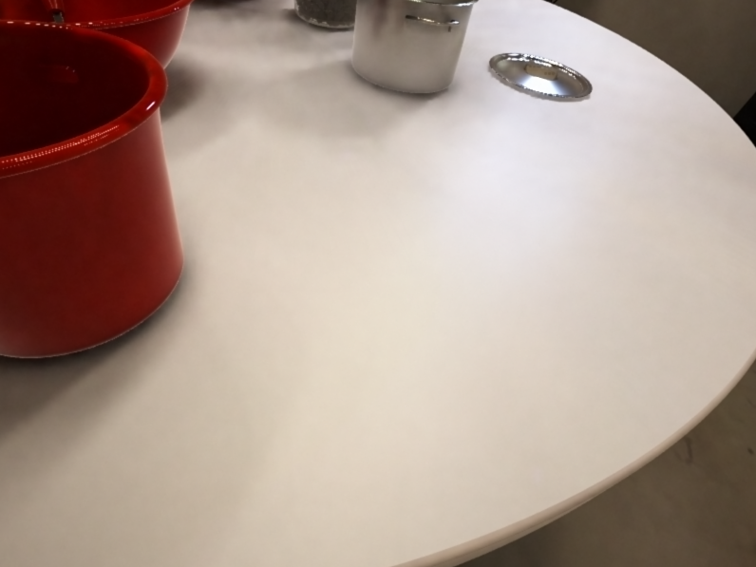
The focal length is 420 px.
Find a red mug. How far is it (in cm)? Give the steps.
Location: (4, 140)
Opposite edges: (42, 22), (42, 356)
Size in the image = 356 - 22 = 334 px
Actual size: about 10.9 cm
Depth = focal length * actual size / size in the image = 420 * 10.9 / 334 = 13.7 cm
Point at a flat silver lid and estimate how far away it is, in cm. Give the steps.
Location: (526, 77)
Opposite edges: (489, 60), (591, 90)
Size in the image = sqrt((591 - 489)^2 + (90 - 60)^2) = 106 px
Actual size: about 9.9 cm
Depth = focal length * actual size / size in the image = 420 * 9.9 / 106 = 39.2 cm
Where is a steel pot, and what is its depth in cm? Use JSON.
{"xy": [410, 6], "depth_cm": 29.1}
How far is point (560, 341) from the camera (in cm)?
17.8
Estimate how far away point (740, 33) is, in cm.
165.4
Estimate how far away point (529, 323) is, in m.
0.182
